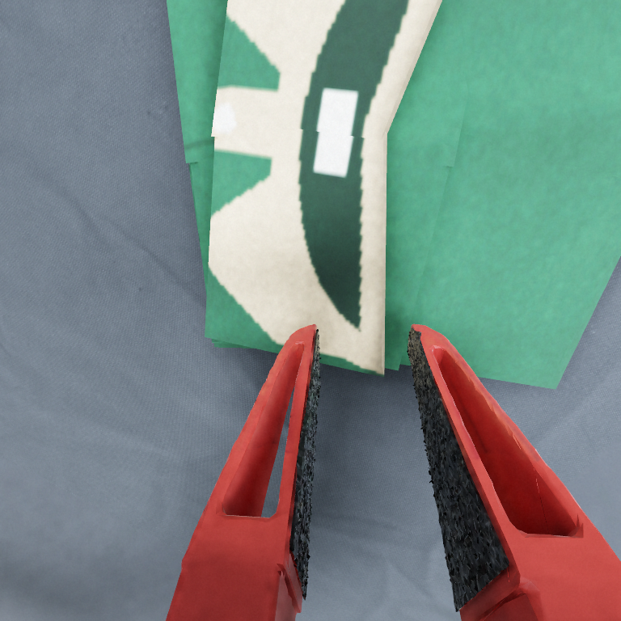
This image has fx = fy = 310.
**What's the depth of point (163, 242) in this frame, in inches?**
It's roughly 6.4 inches from the lens.

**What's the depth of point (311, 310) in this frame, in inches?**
It's roughly 4.9 inches from the lens.

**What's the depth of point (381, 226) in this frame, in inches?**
It's roughly 4.3 inches from the lens.

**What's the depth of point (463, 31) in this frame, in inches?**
It's roughly 3.9 inches from the lens.

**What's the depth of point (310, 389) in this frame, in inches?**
It's roughly 2.8 inches from the lens.

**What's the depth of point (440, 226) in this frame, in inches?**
It's roughly 4.5 inches from the lens.

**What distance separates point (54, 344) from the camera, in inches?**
Estimated at 7.7 inches.

